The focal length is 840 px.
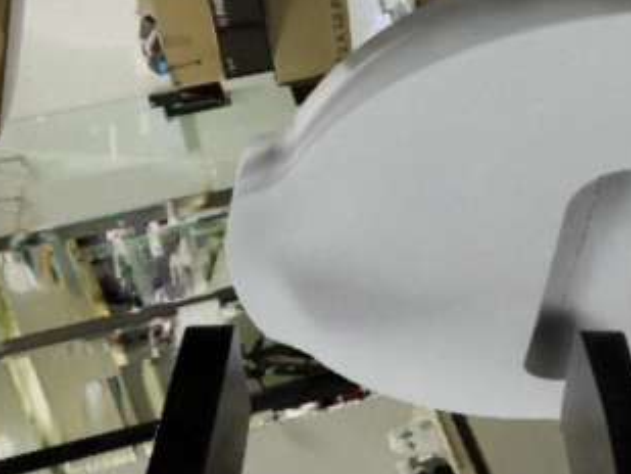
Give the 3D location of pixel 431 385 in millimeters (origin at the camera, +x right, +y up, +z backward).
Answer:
(22, -28, -159)

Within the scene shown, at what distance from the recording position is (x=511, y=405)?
16.5 centimetres

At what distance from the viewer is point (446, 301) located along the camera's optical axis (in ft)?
0.431

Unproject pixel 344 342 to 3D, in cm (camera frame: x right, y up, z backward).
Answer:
(0.5, -1.8, -14.8)

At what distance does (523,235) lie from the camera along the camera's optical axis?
0.116 metres

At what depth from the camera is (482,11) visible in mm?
95

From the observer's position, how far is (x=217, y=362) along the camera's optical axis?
0.381ft

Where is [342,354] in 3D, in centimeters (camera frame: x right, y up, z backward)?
(0.5, -2.1, -15.2)

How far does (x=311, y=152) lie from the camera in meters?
0.108

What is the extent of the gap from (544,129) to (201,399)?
0.056m

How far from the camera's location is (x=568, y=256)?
13.8 cm

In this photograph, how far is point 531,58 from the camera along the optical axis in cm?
9.2

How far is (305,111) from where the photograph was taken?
11.6cm
